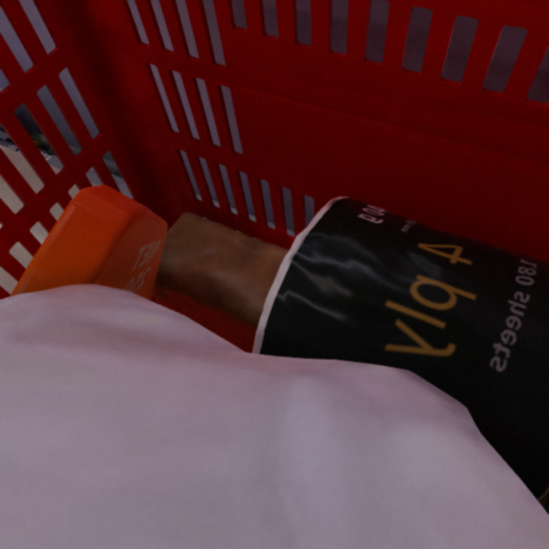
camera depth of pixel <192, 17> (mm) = 196
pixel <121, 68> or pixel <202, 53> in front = pixel <202, 53>
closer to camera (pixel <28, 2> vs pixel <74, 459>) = pixel <74, 459>
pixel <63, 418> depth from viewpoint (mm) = 79
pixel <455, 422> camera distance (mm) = 66
